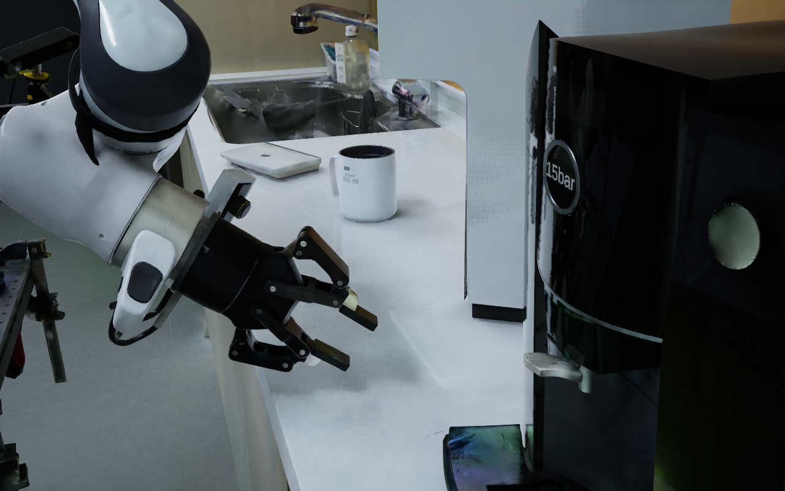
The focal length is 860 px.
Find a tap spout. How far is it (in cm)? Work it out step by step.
Pixel: (309, 15)
Opposite edges: (290, 20), (358, 12)
Size in pixels = sqrt((358 - 290)**2 + (20 - 12)**2) = 68 px
True size ~ 15.2 cm
Depth = focal length * true size / size in pixels = 860 * 15.2 / 68 = 192.2 cm
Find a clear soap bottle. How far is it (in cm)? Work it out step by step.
Pixel: (355, 58)
Opposite edges: (351, 40), (354, 91)
Size in pixels = sqrt((354 - 351)**2 + (91 - 40)**2) = 51 px
True size ~ 13.6 cm
Depth = focal length * true size / size in pixels = 860 * 13.6 / 51 = 229.3 cm
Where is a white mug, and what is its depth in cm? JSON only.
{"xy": [376, 190], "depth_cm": 123.2}
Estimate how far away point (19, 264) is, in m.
1.345
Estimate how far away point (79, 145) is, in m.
0.691
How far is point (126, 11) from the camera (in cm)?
65.2
